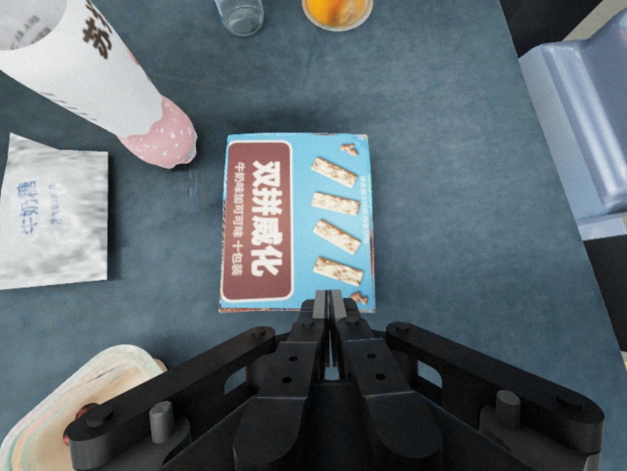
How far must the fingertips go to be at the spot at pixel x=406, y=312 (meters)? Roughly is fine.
About 0.17 meters
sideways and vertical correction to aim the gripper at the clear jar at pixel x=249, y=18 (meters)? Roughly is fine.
0.09 meters to the left and 0.26 meters up
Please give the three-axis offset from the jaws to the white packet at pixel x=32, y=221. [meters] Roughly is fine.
0.28 meters to the left, 0.03 meters up and 0.12 meters forward
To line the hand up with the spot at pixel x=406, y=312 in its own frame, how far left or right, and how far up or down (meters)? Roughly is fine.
0.08 meters to the right and 0.06 meters down
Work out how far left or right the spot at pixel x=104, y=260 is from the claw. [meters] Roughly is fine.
0.22 meters to the left
